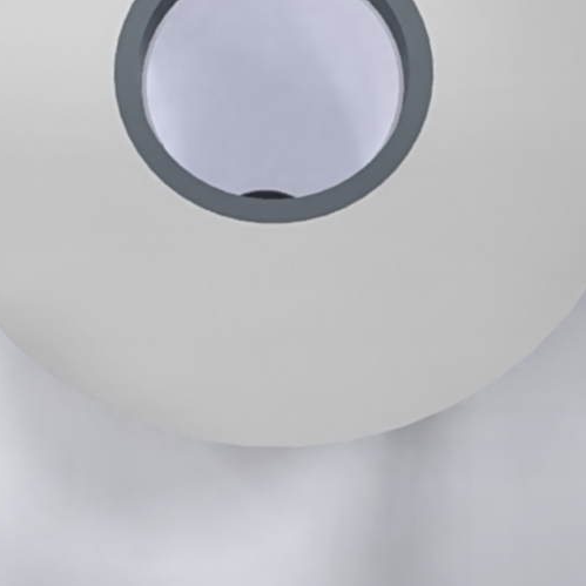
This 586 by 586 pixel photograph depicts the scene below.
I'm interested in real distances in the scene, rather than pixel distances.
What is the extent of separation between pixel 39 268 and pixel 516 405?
4.14 inches

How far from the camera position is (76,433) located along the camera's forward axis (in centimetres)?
15.5

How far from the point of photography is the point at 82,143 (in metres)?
0.075

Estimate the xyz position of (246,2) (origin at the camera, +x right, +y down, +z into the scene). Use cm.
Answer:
(-0.5, -2.8, 8.7)

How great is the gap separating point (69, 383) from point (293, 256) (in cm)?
2.0

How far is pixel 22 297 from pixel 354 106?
0.152ft

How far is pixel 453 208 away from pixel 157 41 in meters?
0.030

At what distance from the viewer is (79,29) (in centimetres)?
7.6

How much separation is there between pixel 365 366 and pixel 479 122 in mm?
22

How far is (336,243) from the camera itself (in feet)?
0.243

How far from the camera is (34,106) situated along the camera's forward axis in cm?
7.5

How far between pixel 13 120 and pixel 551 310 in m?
0.047

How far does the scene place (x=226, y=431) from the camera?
0.072 meters

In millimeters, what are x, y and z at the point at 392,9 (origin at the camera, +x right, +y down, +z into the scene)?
(9, -24, 77)

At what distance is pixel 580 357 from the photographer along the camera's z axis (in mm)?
160

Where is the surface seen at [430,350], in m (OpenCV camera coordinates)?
(0.011, 0.004, 0.073)

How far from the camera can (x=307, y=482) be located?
6.10 inches

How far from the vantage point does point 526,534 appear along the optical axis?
0.509ft
